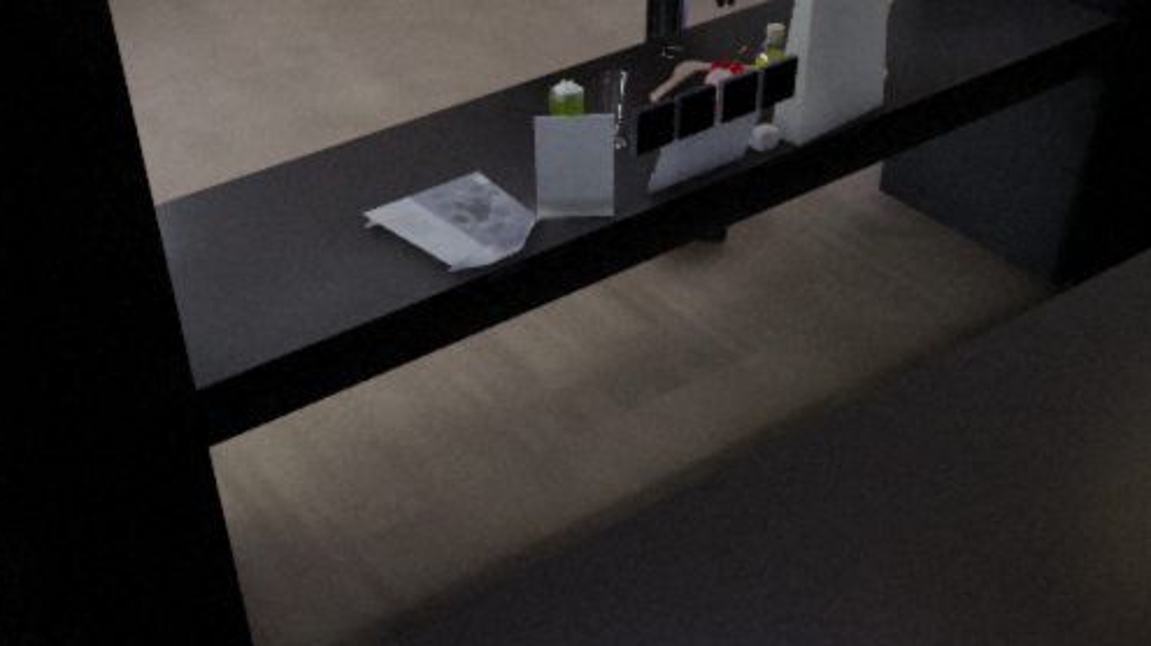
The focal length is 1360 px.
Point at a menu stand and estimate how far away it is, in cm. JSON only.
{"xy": [580, 159], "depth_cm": 257.8}
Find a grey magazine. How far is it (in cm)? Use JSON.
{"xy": [480, 224], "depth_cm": 260.3}
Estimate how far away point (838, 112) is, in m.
2.834
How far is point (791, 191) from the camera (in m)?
2.926
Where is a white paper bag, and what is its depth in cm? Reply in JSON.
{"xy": [840, 22], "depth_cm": 270.6}
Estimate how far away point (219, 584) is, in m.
2.468
